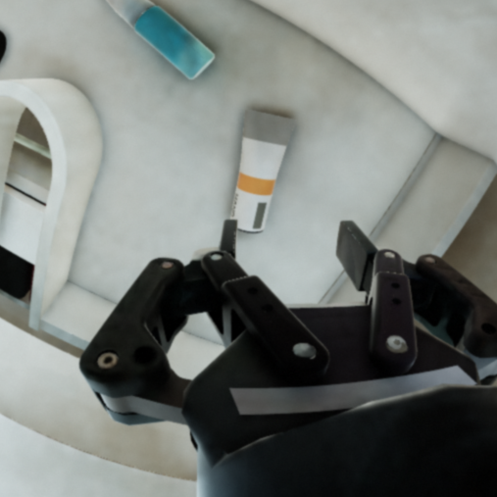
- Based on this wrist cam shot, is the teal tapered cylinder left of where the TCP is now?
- Yes.
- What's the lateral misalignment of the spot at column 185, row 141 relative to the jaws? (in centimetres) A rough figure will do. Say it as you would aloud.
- Left seven centimetres.
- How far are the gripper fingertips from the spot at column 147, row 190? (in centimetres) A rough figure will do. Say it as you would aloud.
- Fifteen centimetres.
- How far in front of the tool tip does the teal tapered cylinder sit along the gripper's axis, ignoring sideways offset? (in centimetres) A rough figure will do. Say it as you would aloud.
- Eight centimetres.
